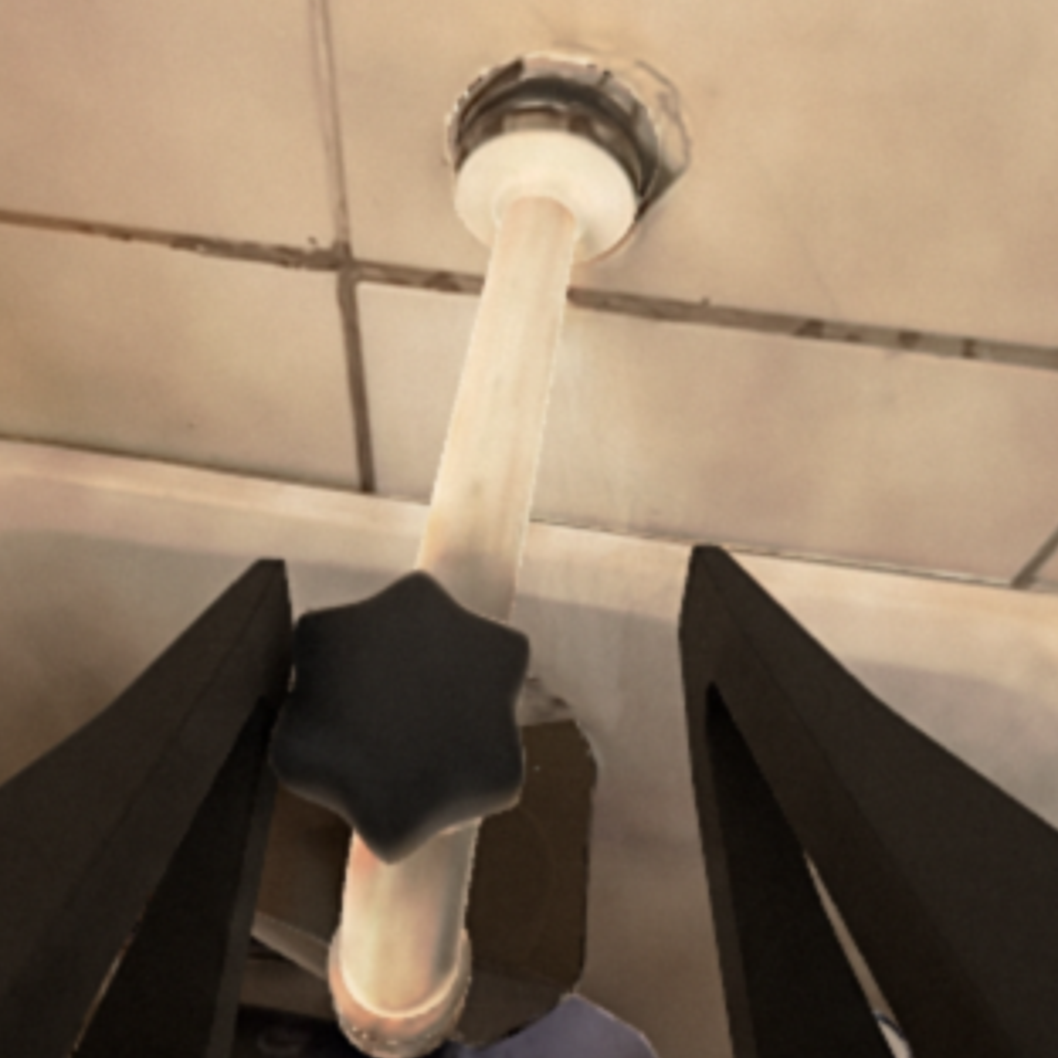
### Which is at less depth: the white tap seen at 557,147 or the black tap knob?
The black tap knob

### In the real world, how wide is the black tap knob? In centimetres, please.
2.5 cm

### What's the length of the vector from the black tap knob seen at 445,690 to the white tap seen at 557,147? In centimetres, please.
13.7 cm

